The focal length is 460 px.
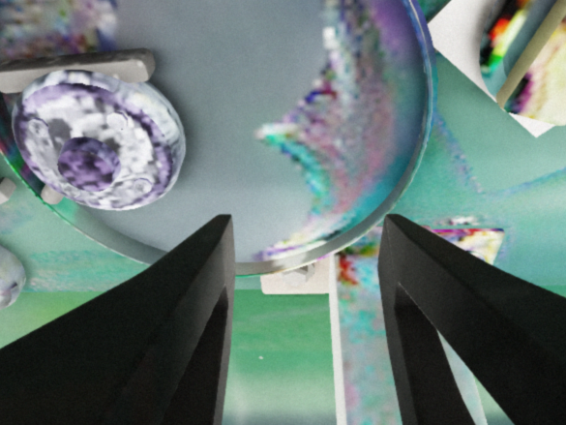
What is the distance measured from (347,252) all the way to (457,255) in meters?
0.13

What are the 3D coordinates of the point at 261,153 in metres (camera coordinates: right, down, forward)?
(-0.007, -0.020, 0.156)

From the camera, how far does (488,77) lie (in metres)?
0.14

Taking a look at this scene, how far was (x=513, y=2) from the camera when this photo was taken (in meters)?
0.12

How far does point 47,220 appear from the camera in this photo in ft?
0.67

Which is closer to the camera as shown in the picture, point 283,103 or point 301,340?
point 283,103

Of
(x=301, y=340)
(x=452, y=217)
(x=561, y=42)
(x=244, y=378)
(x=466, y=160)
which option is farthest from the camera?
(x=244, y=378)

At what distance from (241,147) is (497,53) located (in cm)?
8.3

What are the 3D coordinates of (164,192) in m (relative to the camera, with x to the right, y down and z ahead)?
(-0.040, -0.007, 0.156)

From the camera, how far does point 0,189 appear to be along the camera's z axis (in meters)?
0.18

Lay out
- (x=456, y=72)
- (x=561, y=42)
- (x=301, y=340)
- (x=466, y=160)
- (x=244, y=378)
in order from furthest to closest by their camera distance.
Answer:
(x=244, y=378) → (x=301, y=340) → (x=466, y=160) → (x=456, y=72) → (x=561, y=42)

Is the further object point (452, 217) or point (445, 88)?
point (452, 217)

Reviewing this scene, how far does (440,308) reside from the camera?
62mm

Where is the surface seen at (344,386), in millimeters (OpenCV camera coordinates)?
(20, 57, 152)

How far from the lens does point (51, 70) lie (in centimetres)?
13.0

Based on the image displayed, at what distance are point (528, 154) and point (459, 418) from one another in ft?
0.43

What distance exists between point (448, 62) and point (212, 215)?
9.8 cm

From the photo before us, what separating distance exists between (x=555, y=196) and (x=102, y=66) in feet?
0.57

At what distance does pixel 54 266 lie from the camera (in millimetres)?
227

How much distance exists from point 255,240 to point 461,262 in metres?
0.13

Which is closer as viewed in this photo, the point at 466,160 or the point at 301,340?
the point at 466,160

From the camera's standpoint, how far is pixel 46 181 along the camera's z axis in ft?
0.50

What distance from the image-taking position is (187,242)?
71mm
